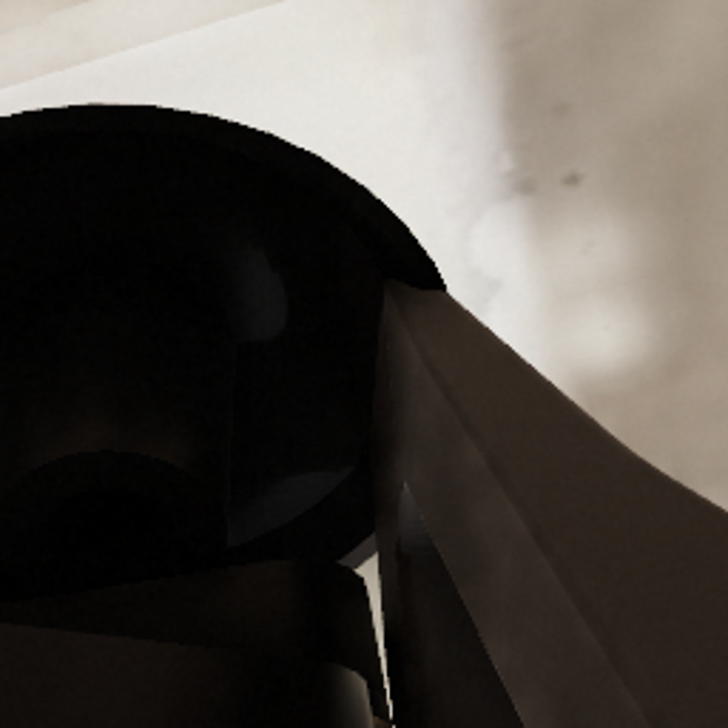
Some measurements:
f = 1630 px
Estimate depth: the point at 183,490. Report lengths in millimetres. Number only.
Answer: 96
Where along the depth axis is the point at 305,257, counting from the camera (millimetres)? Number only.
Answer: 106
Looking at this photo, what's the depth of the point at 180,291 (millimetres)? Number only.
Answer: 106
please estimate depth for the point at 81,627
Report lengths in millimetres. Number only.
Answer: 98
